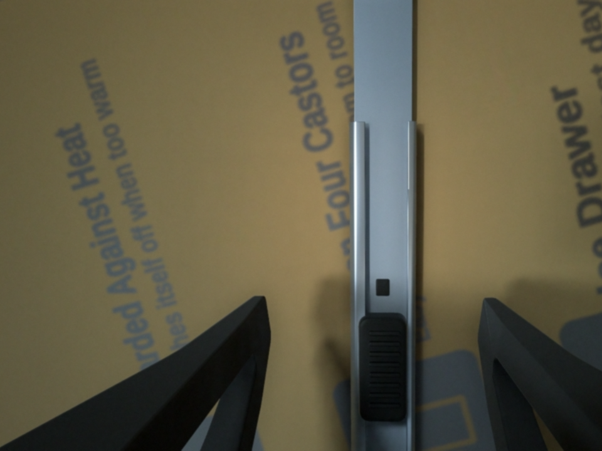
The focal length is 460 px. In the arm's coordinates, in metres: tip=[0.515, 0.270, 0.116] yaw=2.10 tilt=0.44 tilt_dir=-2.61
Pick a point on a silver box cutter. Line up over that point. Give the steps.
Silver box cutter: pixel (382, 144)
Spot straight below the gripper: (374, 298)
Error right in the picture ≈ 0.002 m
Error up in the picture ≈ 0.044 m
Picture right, in the arm's axes = (cos(yaw), sin(yaw)) = (cos(2.10), sin(2.10)) = (-0.505, 0.863)
Picture up, in the arm's axes = (-sin(yaw), cos(yaw)) = (-0.863, -0.505)
Move = error right · picture right + error up · picture up = 0.002 · (-0.505, 0.863) + 0.044 · (-0.863, -0.505) = (-0.039, -0.020) m
Goal = tip + move = (0.515, 0.270) + (-0.039, -0.020) = (0.476, 0.250) m
Length of the move = √((-0.039)² + (-0.020)²) = 0.044 m
Lined up already (within 0.02 m)? 0.044 ≥ 0.02, so no
